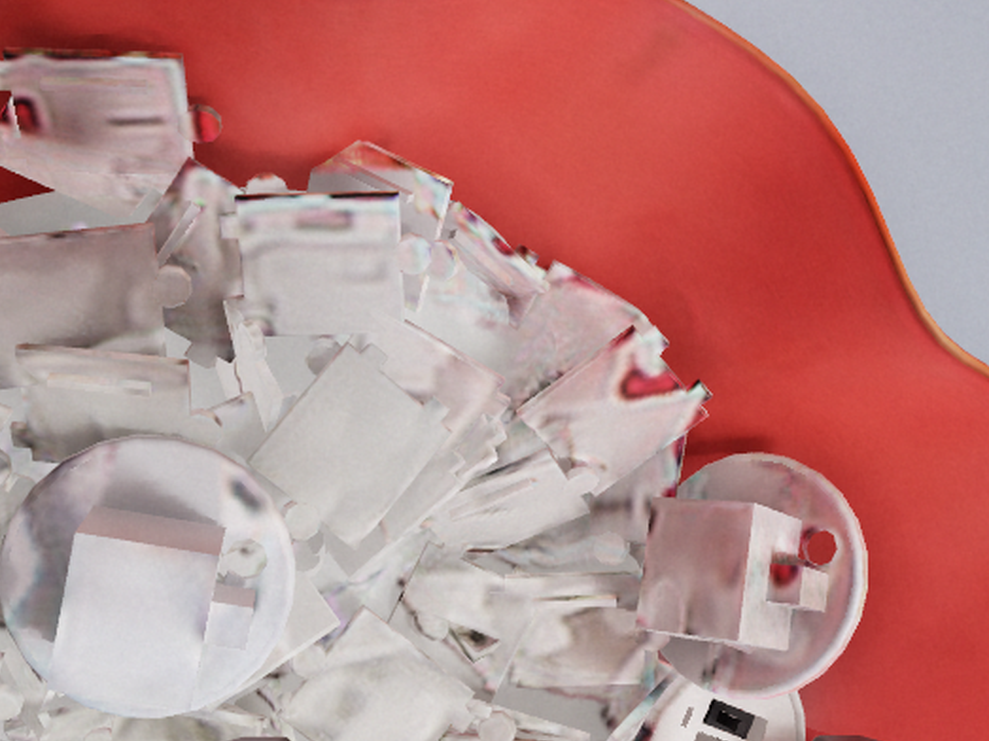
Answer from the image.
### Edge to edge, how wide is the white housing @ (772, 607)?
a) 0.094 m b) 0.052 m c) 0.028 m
c

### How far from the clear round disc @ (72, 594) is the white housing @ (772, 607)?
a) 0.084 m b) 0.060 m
a

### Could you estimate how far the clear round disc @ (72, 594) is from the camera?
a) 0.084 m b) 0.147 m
b

